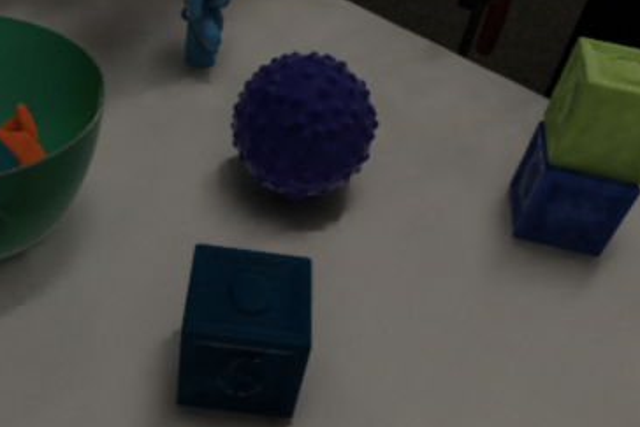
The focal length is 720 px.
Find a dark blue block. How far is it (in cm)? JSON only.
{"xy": [236, 357], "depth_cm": 30.5}
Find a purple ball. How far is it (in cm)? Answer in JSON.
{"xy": [296, 120], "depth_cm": 39.0}
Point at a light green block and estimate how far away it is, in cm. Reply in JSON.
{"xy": [596, 120], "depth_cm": 39.0}
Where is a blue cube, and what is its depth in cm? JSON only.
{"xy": [579, 195], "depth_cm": 41.8}
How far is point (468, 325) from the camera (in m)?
0.390
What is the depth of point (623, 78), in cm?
38.5
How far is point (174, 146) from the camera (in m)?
0.473
